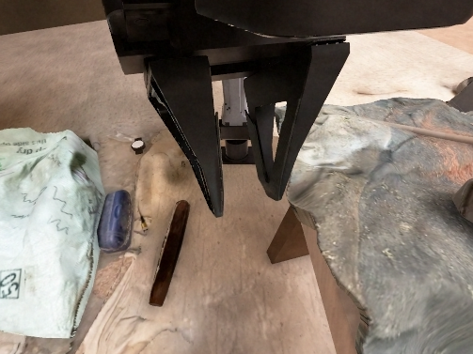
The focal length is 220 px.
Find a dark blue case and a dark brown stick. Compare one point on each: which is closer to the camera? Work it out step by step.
Dark blue case: pixel (116, 216), depth ≈ 49.2 cm
Dark brown stick: pixel (167, 252), depth ≈ 42.9 cm
Comparison: 42.9 < 49.2
Closer: dark brown stick
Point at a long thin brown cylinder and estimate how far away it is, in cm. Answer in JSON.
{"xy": [417, 130], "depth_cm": 24.1}
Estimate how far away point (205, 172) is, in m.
0.105
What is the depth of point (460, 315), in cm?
12.4
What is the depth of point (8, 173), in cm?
48.6
